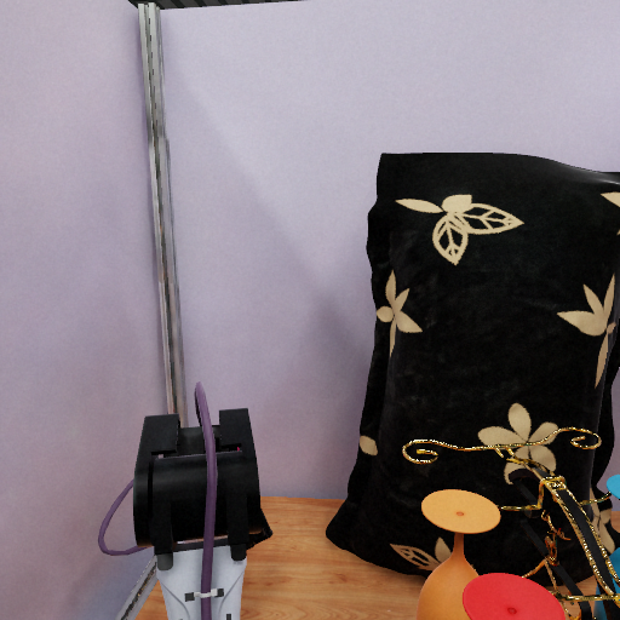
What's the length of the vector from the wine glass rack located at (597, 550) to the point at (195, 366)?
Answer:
794 mm
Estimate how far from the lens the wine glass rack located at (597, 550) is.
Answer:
504 mm
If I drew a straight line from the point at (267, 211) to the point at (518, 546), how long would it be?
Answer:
687 mm
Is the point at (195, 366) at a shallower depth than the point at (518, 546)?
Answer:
no
